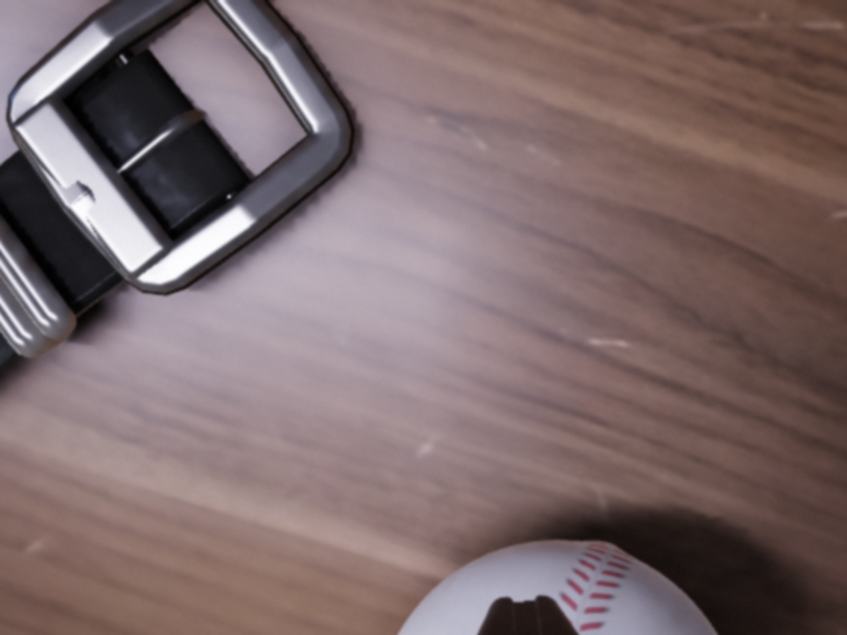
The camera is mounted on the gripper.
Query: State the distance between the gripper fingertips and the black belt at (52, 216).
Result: about 16.5 centimeters
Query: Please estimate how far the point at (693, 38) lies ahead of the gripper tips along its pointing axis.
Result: about 15.2 centimeters
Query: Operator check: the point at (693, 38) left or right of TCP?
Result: right
